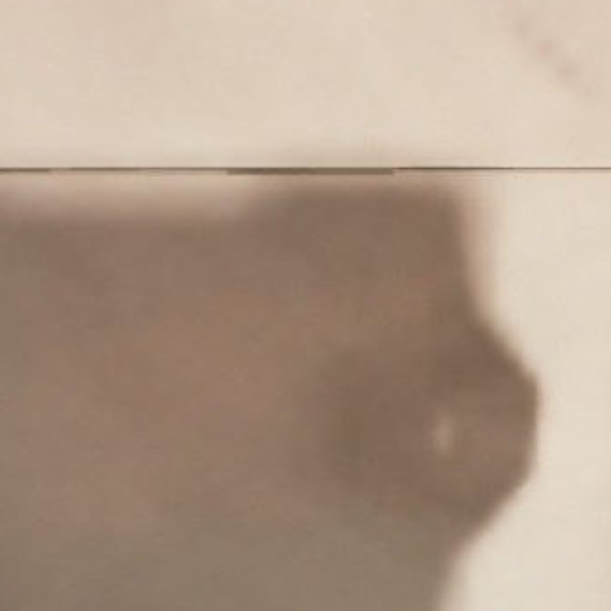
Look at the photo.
In the actual world, point (325, 184) is how far from point (132, 325)? Reply in plain English. -> The 3D distance between point (325, 184) and point (132, 325) comes to 2.8 cm.
Between point (101, 453) and point (592, 123), what's the distance? Reply in plain English. -> Between point (101, 453) and point (592, 123), the distance is 7.0 cm.
Would you say point (583, 67) or point (132, 325) is farther from the camera? Reply in plain English. -> Of point (583, 67) and point (132, 325), the one with the larger depth is point (132, 325).
For this image, is point (592, 123) less than 6.2 cm away from the camera? Answer yes or no. -> no
How far away does point (273, 377) sit from the point where this was shot? Reply in plain English. -> Point (273, 377) has a depth from the camera of 14.3 cm.
what is distance between point (273, 377) and point (65, 143)
Reply in plain English. -> The Euclidean distance from point (273, 377) to point (65, 143) measures 3.6 cm.
